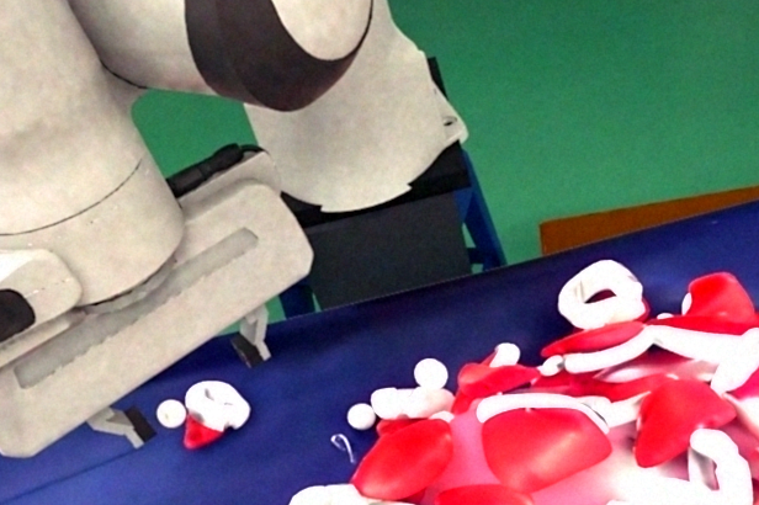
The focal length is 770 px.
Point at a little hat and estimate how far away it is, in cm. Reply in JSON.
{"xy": [620, 288], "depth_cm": 48.3}
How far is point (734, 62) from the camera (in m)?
1.96
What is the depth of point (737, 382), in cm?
38.2
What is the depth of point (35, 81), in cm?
30.3
